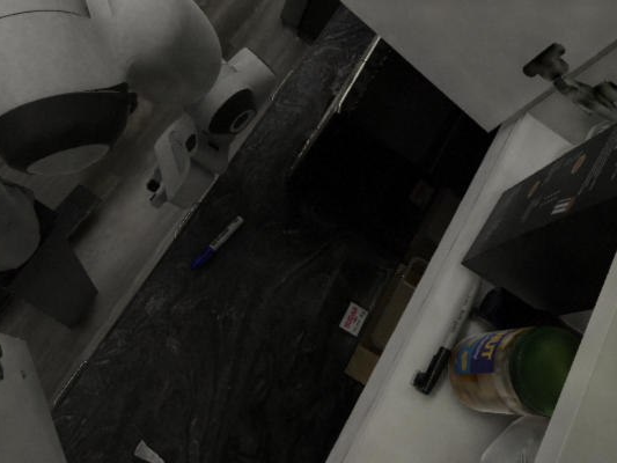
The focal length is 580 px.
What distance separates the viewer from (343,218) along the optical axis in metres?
1.165

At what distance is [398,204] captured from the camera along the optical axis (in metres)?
0.996

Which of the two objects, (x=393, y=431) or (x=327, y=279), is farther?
(x=327, y=279)

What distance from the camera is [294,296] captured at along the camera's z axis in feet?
3.694

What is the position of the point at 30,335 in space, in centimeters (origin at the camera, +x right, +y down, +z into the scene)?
(-85.8, 32.0, 178.4)

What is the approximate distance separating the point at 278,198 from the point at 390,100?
365 mm

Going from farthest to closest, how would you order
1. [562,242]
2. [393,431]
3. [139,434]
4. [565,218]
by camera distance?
[139,434]
[393,431]
[562,242]
[565,218]

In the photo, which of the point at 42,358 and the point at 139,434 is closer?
the point at 139,434

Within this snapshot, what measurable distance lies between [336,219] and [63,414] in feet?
2.017

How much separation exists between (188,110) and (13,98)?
415 mm

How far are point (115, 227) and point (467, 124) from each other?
1364 millimetres

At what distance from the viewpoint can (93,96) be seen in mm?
450

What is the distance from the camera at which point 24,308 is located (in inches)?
70.77

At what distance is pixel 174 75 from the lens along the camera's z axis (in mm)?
535

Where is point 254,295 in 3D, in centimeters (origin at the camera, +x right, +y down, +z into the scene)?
(-10.4, 12.2, 110.6)

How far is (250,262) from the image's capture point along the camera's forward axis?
112.0 cm

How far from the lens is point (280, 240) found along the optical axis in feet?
3.761
